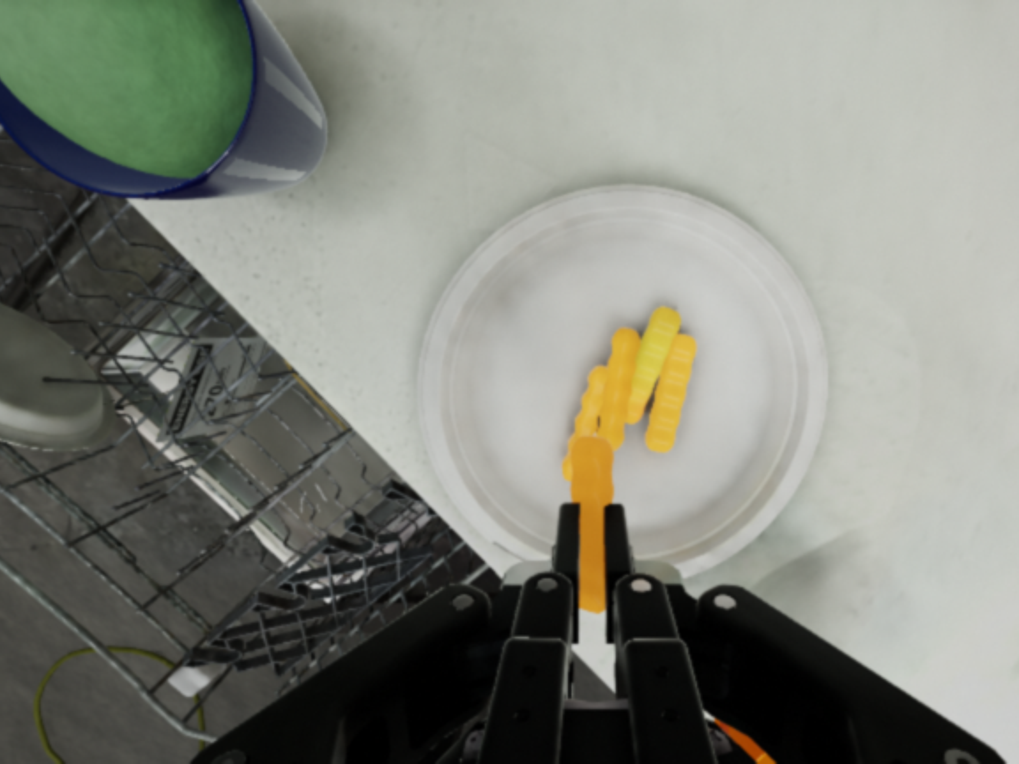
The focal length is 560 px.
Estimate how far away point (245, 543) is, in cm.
119.0
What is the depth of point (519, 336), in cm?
24.7
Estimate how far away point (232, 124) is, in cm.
16.0
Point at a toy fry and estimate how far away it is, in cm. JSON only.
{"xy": [666, 388], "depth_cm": 24.4}
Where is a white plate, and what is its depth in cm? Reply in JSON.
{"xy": [2, 359], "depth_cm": 43.6}
